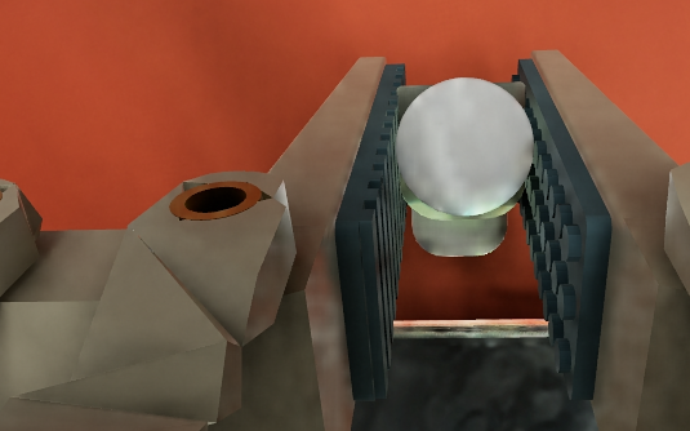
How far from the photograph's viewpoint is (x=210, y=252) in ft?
0.124

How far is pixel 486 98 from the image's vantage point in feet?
0.227

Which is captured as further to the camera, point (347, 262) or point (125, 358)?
point (347, 262)

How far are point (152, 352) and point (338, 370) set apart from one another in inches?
0.94

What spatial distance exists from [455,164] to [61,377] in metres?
0.042

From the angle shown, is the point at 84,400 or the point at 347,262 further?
the point at 347,262

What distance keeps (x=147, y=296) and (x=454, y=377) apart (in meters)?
0.094

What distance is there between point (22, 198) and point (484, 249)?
0.077 m

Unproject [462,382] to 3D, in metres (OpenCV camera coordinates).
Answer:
(0.022, 0.031, 0.120)

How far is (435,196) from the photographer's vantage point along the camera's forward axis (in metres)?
0.070

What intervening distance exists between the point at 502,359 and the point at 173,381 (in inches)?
3.90

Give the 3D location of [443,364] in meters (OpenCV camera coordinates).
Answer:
(0.018, 0.028, 0.121)

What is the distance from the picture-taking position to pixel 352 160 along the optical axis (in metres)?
0.064

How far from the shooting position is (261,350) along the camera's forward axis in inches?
1.71

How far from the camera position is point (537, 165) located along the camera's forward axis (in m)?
0.071

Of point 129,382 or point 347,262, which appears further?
point 347,262

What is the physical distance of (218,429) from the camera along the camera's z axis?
4.7 cm

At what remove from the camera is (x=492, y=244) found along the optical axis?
0.111 m

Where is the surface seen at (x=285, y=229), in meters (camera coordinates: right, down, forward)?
(-0.004, 0.001, 0.042)

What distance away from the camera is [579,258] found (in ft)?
0.174
